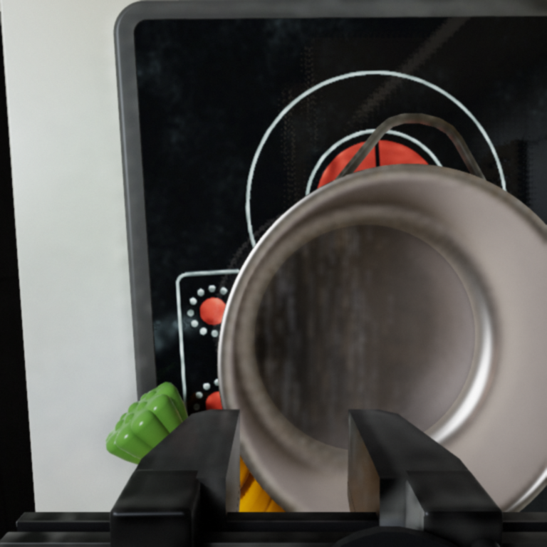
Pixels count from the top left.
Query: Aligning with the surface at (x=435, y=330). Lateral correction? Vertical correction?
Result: right by 6.1 centimetres and up by 1.2 centimetres
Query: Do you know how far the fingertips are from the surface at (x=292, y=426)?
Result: 8.4 centimetres
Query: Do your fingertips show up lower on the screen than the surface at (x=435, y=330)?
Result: yes
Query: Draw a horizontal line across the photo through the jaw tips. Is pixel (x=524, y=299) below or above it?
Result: above
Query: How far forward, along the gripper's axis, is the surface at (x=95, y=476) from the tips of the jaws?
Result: 7.7 centimetres
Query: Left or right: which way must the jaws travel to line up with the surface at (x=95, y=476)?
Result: left
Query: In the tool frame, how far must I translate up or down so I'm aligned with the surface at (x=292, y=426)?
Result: down by 2.5 centimetres
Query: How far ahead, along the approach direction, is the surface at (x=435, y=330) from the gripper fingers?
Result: 9.0 centimetres
